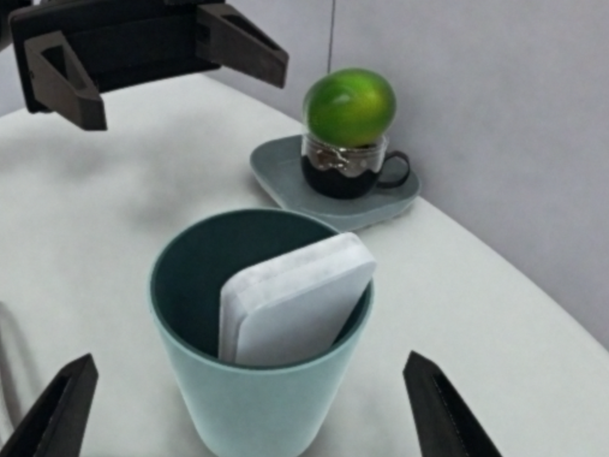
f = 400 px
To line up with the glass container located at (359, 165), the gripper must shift right.
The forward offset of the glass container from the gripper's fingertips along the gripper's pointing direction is 0.216 meters.
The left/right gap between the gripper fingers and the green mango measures 0.056 meters to the right.
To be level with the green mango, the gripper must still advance 0.210 meters.
